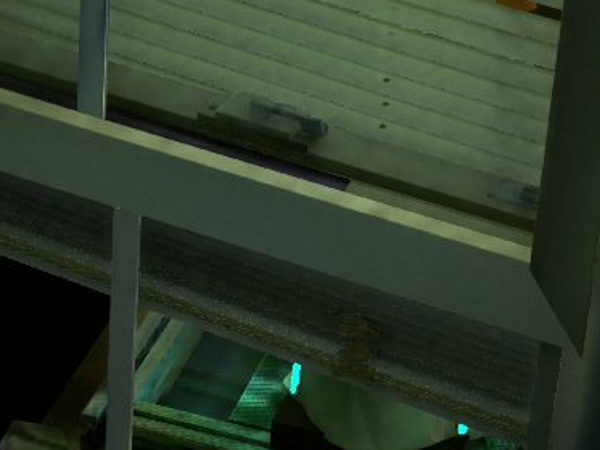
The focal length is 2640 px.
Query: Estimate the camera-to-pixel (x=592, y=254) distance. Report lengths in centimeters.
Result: 124 centimetres
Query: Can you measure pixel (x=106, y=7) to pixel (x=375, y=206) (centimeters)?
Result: 17 centimetres
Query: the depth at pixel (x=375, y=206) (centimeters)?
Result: 130 centimetres
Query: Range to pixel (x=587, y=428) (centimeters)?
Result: 129 centimetres
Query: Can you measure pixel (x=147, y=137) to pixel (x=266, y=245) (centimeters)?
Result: 8 centimetres
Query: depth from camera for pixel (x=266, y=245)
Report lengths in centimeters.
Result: 133 centimetres
